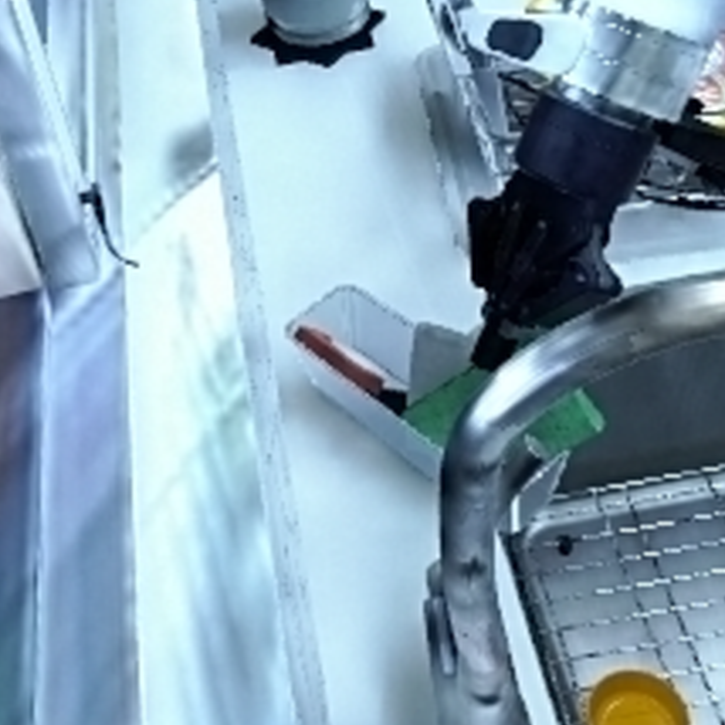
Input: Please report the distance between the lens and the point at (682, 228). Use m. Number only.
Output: 1.043
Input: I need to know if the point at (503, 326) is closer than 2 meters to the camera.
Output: Yes
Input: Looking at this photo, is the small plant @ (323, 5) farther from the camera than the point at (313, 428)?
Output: Yes
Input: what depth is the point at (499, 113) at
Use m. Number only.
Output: 1.055
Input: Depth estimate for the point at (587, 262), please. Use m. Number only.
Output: 0.708
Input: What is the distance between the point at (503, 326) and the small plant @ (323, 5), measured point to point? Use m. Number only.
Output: 0.588
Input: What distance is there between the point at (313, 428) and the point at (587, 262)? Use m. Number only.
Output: 0.303
